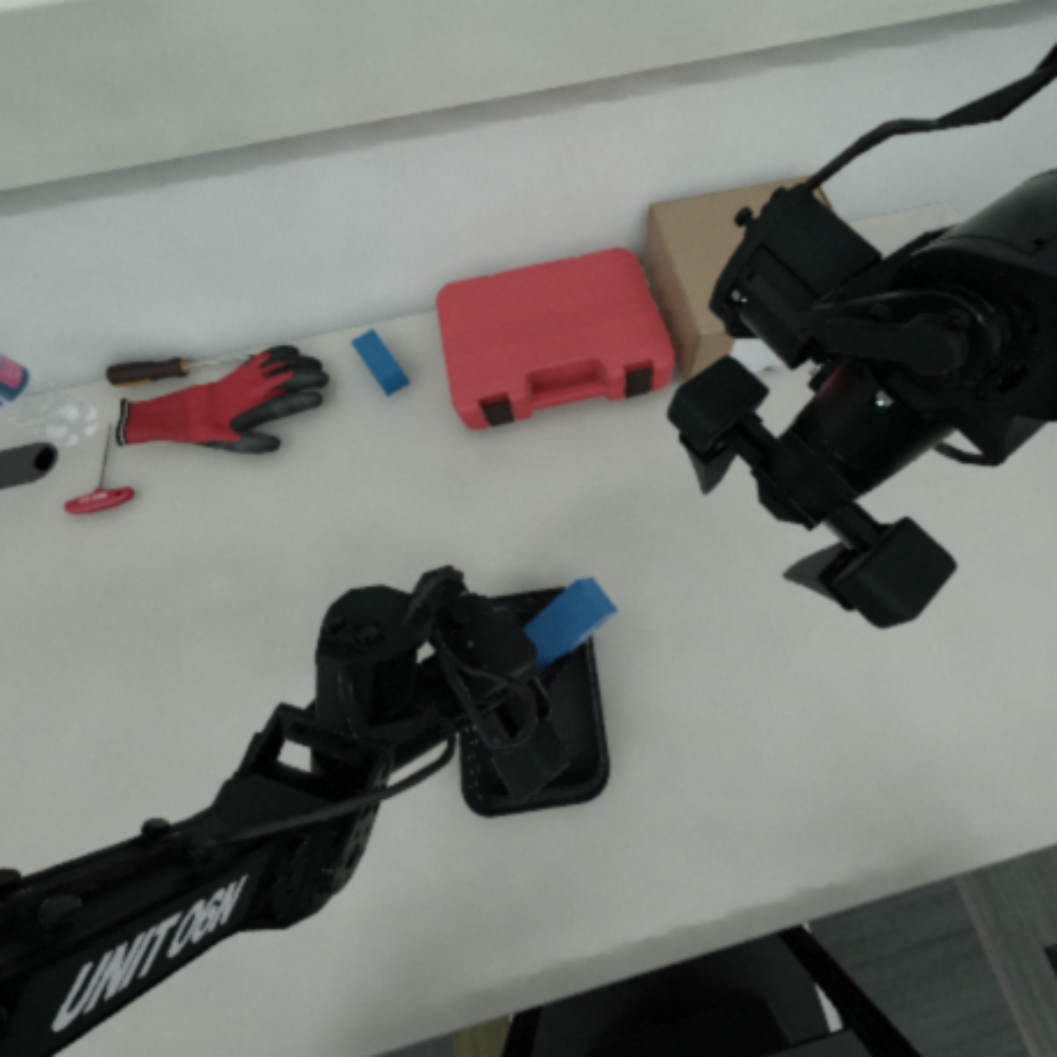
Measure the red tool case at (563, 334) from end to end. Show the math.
Real span ≈ 28.2 cm
Opposite edges: (445, 360), (660, 314)
Apparent span = √((660 − 445)² + (360 − 314)²) = 220 px
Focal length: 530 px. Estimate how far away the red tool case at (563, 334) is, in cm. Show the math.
Distance from the camera = focal length × real span / apparent span = 530 × 28.2 / 220 = 67.9 cm
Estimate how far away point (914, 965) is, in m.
1.044
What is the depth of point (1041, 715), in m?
0.552
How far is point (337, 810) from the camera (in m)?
0.254
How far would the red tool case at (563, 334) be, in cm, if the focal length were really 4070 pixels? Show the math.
Distance from the camera = focal length × real span / apparent span = 4070 × 28.2 / 220 = 521.7 cm
